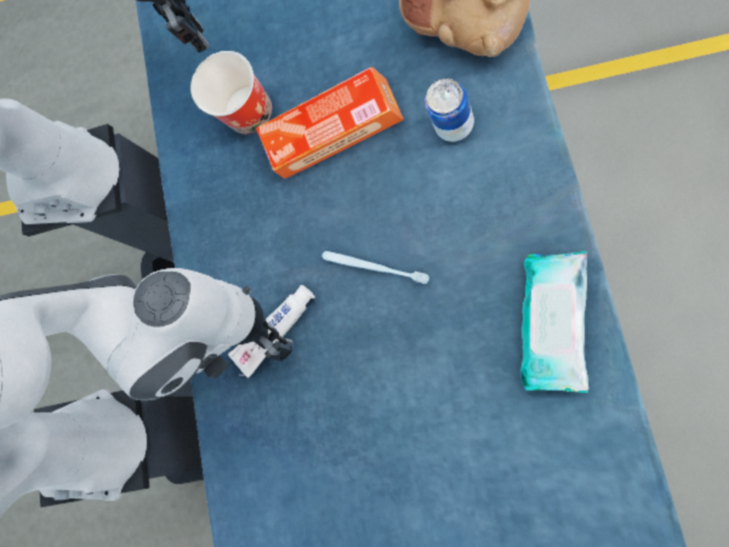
Query: Estimate the distance between the camera and point (229, 471).
A. 1124 millimeters B. 2407 millimeters C. 525 millimeters D. 245 millimeters
Result: A. 1124 millimeters
Query: the depth at the orange box at (347, 103)?
A. 1132 millimeters B. 699 millimeters C. 1832 millimeters
Result: A. 1132 millimeters
Query: How far is point (472, 0) from me, looking through this camera?
A. 583 millimeters B. 1042 millimeters
Result: B. 1042 millimeters
